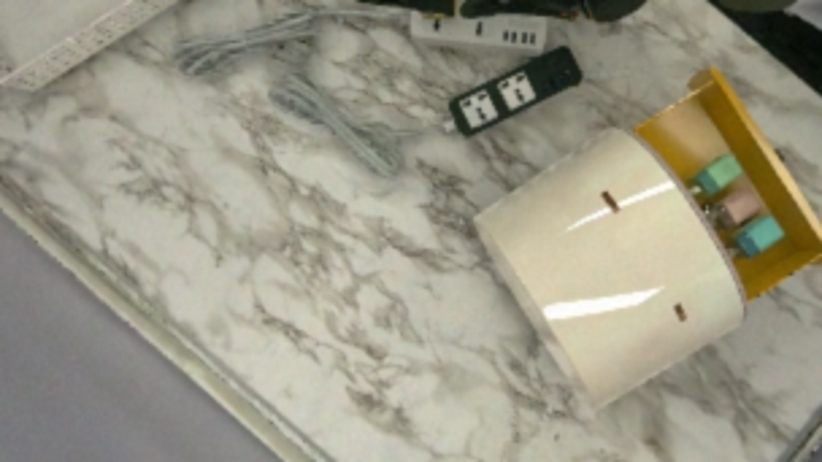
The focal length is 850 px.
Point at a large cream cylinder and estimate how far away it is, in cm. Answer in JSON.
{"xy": [588, 217], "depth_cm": 75.9}
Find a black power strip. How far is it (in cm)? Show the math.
Pixel: (547, 79)
Edge pixels: (446, 126), (575, 62)
Size in pixels = √((575 - 446)² + (126 - 62)²) = 144 px
True size ≈ 16.8 cm
Distance from the camera = focal length × true size / size in pixels = 850 × 16.8 / 144 = 99.2 cm
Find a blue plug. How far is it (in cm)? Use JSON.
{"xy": [766, 225], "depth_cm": 86.7}
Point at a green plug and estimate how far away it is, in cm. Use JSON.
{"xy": [707, 182], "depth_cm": 86.9}
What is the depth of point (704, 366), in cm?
99.0
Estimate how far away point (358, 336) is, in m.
0.98
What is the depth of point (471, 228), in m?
1.00
